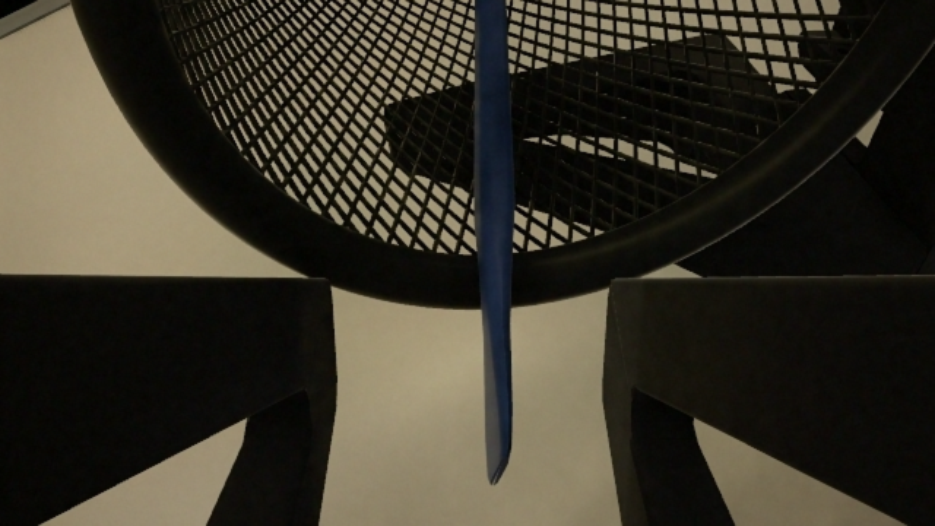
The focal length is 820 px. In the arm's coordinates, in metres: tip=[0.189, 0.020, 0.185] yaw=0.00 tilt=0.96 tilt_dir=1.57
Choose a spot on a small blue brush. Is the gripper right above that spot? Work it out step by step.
Small blue brush: at (488, 27)
Spot straight below the gripper: below the picture
Gap right in the picture: about 0.002 m
Gap up in the picture: about 0.053 m
Picture right, in the arm's axes = (cos(yaw), sin(yaw)) = (cos(0.00), sin(0.00)) = (1.000, 0.000)
Picture up, in the arm's axes = (-sin(yaw), cos(yaw)) = (0.000, 1.000)
Move = gap right * picture right + gap up * picture up = 0.002 * (1.000, 0.000) + 0.053 * (0.000, 1.000) = (0.002, 0.053) m
Goal = tip + move = (0.189, 0.020) + (0.002, 0.053) = (0.191, 0.073) m
Length of the move = sqrt(0.002^2 + 0.053^2) = 0.053 m
Lined up (within 0.02 m)? 0.053 >= 0.02, so no
